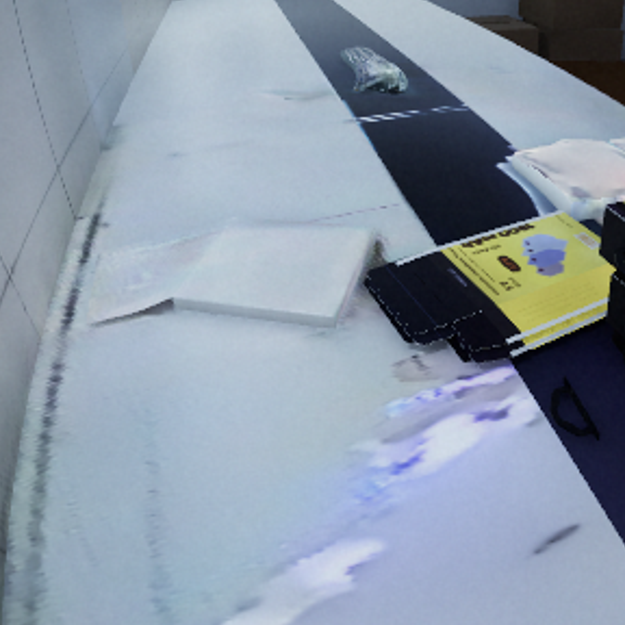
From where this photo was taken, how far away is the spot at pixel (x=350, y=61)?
1.149m
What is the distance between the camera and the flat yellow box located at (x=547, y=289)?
0.500m
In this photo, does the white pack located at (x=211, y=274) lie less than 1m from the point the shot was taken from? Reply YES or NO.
YES
